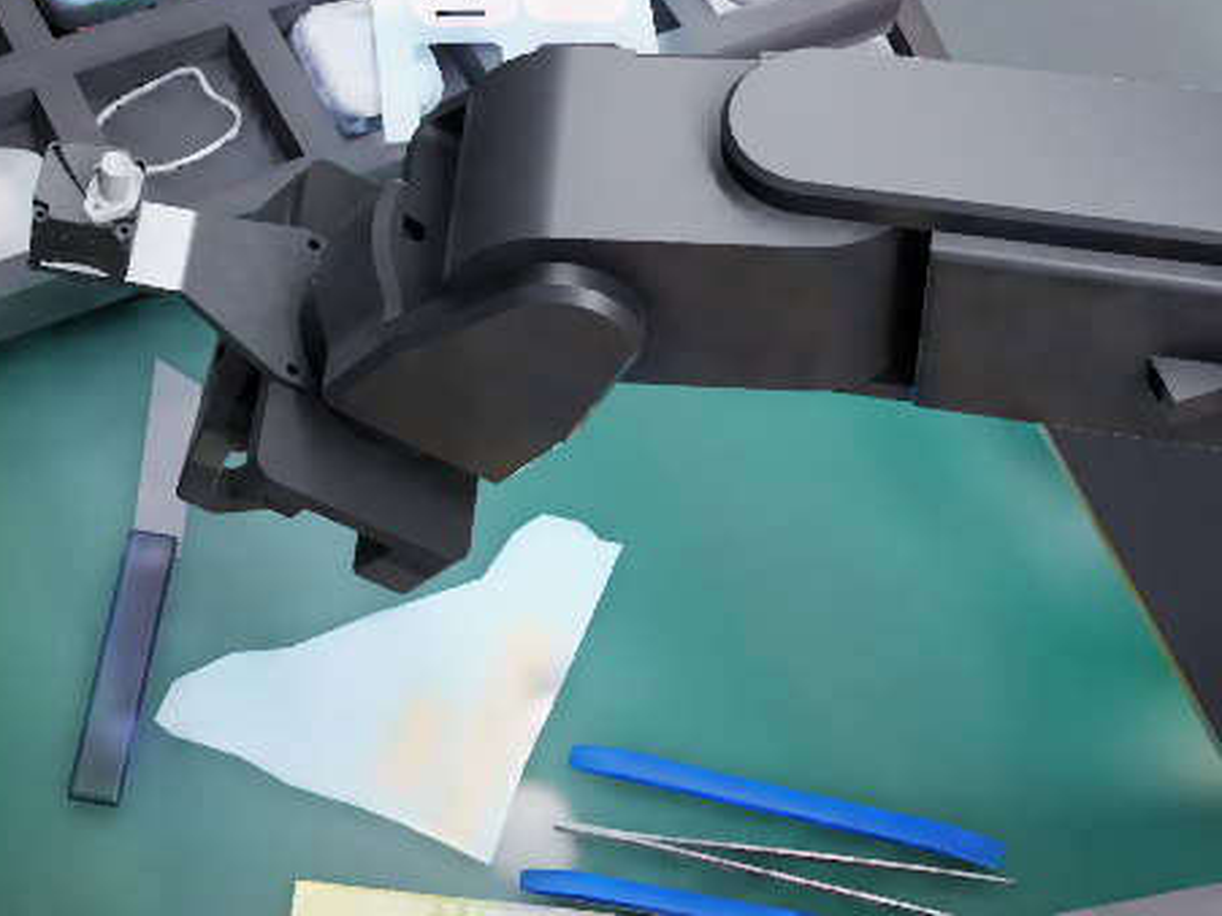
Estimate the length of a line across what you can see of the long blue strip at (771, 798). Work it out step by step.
Real size: about 13.0 cm
Edge pixels: (569, 751), (1002, 853)
Apparent size = sqrt((1002 - 569)^2 + (853 - 751)^2) = 445 px
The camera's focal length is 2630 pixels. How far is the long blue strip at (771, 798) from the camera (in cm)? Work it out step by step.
Distance = focal length * real size / apparent size = 2630 * 13.0 / 445 = 76.8 cm
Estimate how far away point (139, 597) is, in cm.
79.6
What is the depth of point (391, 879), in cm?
75.7
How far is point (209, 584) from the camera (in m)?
0.805
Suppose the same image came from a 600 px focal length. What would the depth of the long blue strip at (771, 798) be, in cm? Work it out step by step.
Distance = focal length * real size / apparent size = 600 * 13.0 / 445 = 17.5 cm
